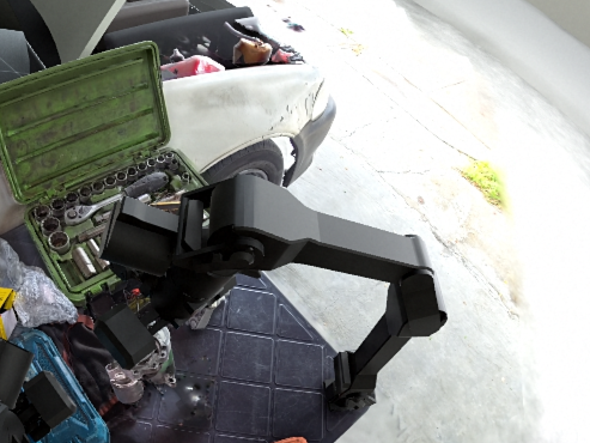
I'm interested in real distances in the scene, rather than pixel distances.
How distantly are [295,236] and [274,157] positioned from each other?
1.108m

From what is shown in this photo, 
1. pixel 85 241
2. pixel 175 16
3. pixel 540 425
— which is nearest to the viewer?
pixel 85 241

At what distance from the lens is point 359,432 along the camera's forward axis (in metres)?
1.412

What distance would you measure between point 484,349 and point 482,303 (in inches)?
10.42

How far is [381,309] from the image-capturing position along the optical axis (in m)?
1.798

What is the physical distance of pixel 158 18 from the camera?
140.4 centimetres

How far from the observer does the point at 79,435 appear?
0.550 m

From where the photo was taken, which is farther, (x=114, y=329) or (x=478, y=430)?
(x=478, y=430)

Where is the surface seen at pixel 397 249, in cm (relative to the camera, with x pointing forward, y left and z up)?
(41.6, -10.0, -2.7)

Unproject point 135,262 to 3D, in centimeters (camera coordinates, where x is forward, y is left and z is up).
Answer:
(36.2, 13.8, -3.5)

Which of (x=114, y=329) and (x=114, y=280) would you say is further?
(x=114, y=280)

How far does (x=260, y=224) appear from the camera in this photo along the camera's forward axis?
0.341m

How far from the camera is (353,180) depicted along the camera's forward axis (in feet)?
7.479

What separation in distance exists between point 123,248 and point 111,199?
1.891ft

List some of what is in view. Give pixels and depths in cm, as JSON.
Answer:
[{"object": "ratchet wrench", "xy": [132, 192], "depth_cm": 89.2}, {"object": "bubble wrap", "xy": [43, 305], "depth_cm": 64.6}]

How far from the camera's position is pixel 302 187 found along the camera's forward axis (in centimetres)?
210.2

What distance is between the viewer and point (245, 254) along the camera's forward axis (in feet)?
1.120

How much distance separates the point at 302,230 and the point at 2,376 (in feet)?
0.994
